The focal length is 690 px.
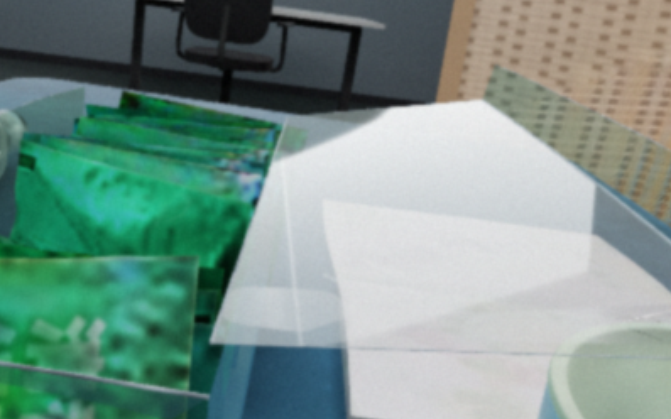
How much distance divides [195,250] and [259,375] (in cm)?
7.5

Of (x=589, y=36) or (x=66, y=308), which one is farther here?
(x=589, y=36)

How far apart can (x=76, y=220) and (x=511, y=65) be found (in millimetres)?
830

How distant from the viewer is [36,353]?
123 millimetres

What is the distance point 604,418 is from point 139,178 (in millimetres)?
165

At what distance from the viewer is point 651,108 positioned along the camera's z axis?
0.961 meters

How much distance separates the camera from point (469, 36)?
3.197 feet

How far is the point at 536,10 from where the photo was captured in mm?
955

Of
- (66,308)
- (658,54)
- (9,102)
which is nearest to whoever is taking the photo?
(66,308)

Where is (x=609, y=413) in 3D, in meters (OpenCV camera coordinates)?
(0.052, 0.039, 0.140)

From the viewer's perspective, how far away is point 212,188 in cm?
24.9

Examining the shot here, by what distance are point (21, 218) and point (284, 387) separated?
0.124 m

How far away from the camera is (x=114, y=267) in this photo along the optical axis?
12.8 cm

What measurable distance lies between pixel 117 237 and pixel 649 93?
881mm

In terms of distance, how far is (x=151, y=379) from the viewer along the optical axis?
5.05 inches

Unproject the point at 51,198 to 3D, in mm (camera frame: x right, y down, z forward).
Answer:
(-106, -4, 247)

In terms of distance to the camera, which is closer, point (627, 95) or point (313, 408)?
point (313, 408)

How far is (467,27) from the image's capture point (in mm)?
971

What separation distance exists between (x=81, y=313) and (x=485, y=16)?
3.027 ft

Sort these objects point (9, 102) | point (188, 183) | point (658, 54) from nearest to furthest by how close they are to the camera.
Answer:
point (188, 183)
point (9, 102)
point (658, 54)

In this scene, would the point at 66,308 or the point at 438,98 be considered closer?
the point at 66,308

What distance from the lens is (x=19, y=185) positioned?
251 mm

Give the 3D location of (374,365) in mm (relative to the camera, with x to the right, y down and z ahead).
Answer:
(16, 65, 291)
